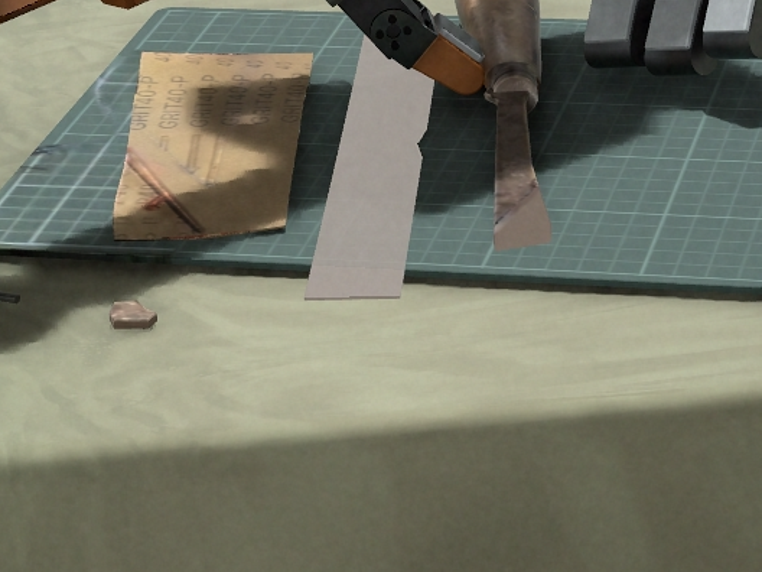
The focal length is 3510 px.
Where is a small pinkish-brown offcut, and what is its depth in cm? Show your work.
Pixel: (140, 315)
Opposite edges: (109, 314), (157, 314)
Size in the image = 157 - 109 = 48 px
Physical size ≈ 1.8 cm
Depth = focal length × physical size / size in the image = 3510 × 1.8 / 48 = 131.6 cm
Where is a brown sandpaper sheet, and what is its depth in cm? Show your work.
Pixel: (189, 133)
Opposite edges: (127, 146), (297, 148)
Size in the image = √((297 - 127)² + (148 - 146)²) = 170 px
Physical size ≈ 7.3 cm
Depth = focal length × physical size / size in the image = 3510 × 7.3 / 170 = 150.7 cm
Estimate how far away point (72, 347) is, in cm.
131.7
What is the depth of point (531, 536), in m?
1.263
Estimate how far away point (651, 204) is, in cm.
139.8
